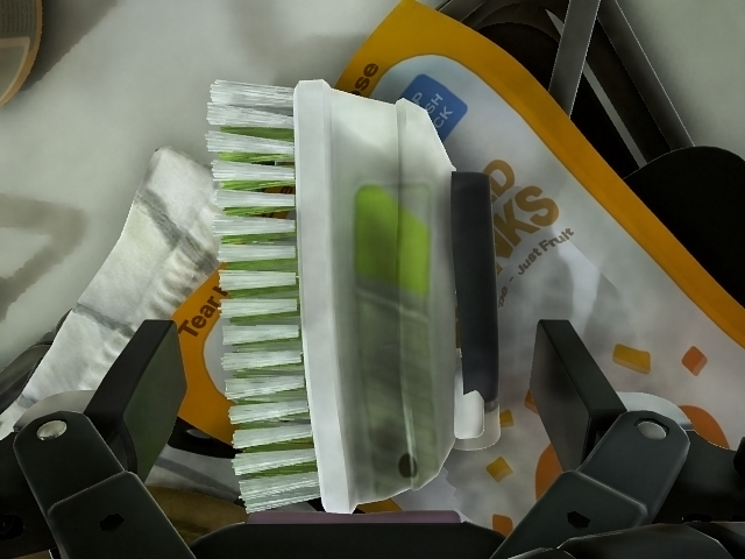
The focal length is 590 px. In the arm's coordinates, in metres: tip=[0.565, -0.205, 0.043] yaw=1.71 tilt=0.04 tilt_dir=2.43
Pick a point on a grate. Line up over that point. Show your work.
Grate: at (655, 94)
Where the gripper would land: (359, 299)
Gap right in the image ~ 0.094 m
Gap up in the image ~ 0.050 m
Image right, in the arm's axes = (cos(yaw), sin(yaw)) = (cos(1.71), sin(1.71)) = (-0.139, 0.990)
Image up, in the arm's axes = (-sin(yaw), cos(yaw)) = (-0.990, -0.139)
Move = gap right * image right + gap up * image up = 0.094 * (-0.139, 0.990) + 0.050 * (-0.990, -0.139) = (-0.063, 0.086) m
Goal = tip + move = (0.565, -0.205) + (-0.063, 0.086) = (0.502, -0.119) m
Length of the move = sqrt((-0.063)**2 + 0.086**2) = 0.107 m
Lined up before moving (within 0.02 m)? 0.107 >= 0.02, so no
